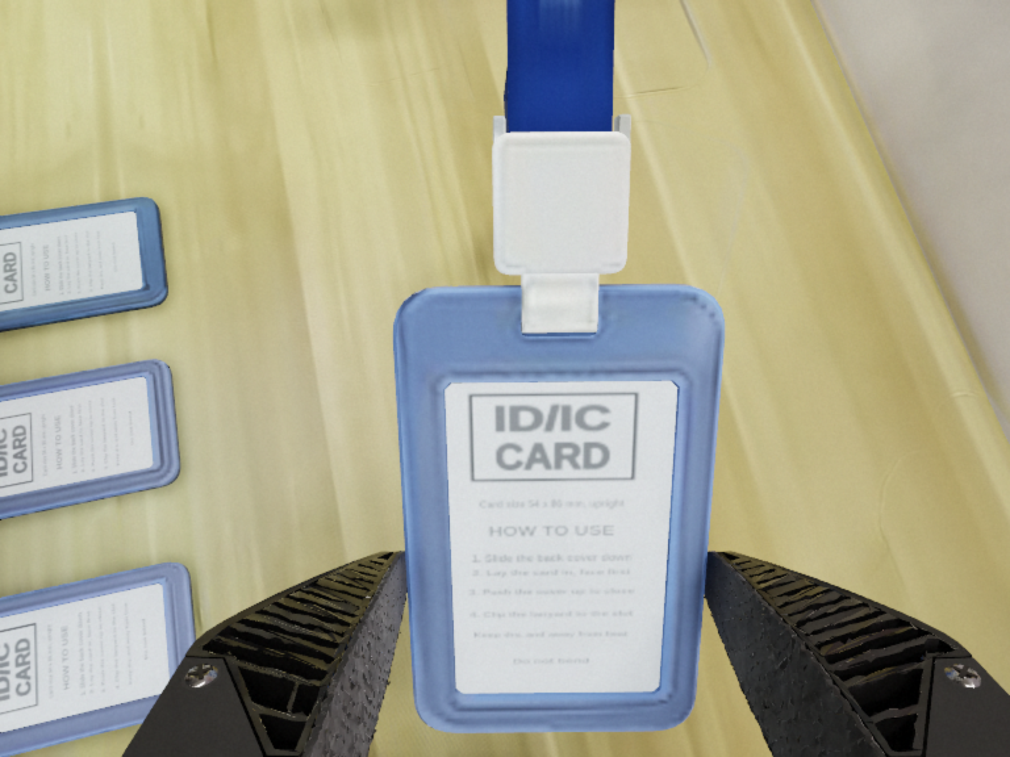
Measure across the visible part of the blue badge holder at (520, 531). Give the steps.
Real size ~ 6.8 cm
Opposite edges: (402, 509), (711, 507)
Size in pixels = sqrt((711 - 402)**2 + (509 - 507)**2) = 309 px
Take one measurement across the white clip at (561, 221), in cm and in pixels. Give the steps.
Real size ~ 3.8 cm
Opposite edges: (561, 131), (561, 332)
Size in pixels = 332 - 131 = 201 px
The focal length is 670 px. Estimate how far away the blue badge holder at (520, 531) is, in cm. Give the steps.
Depth = focal length * real size / size in pixels = 670 * 6.8 / 309 = 14.7 cm
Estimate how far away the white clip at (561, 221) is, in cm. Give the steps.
Depth = focal length * real size / size in pixels = 670 * 3.8 / 201 = 12.7 cm
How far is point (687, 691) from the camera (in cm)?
16.2
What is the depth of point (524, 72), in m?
0.127
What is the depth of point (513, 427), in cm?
14.4
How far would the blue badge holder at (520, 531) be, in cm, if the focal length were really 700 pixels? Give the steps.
Depth = focal length * real size / size in pixels = 700 * 6.8 / 309 = 15.4 cm
